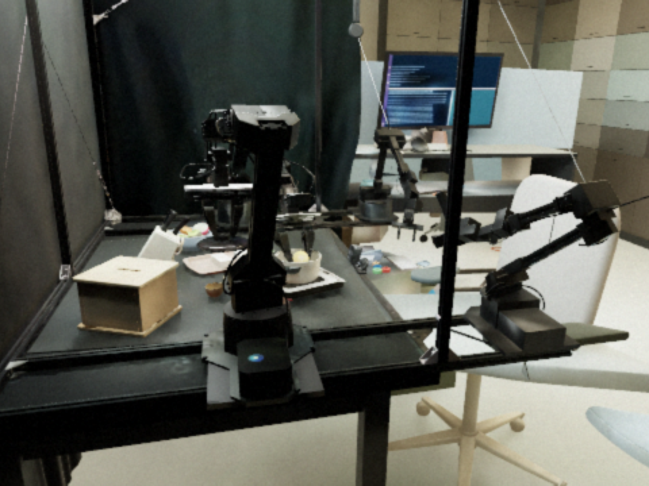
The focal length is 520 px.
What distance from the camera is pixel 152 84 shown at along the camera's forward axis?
6.001 feet

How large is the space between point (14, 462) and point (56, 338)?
10.87 inches

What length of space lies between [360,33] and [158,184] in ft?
2.94

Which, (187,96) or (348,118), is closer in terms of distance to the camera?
(187,96)

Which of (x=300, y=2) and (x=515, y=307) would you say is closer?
(x=515, y=307)

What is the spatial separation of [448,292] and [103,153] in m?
1.42

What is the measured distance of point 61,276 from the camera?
1.33m

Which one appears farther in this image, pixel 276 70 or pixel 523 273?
pixel 276 70

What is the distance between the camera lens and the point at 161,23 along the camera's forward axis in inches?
70.22

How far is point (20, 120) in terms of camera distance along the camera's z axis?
112.6cm

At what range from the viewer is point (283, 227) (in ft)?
4.16

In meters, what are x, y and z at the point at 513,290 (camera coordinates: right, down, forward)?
(0.404, 0.103, 1.086)

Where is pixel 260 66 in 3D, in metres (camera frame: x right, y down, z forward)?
(-0.227, -0.633, 1.893)

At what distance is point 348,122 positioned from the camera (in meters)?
2.10

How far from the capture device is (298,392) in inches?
33.29

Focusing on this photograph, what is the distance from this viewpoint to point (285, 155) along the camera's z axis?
1998 mm

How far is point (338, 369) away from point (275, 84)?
126.9 centimetres
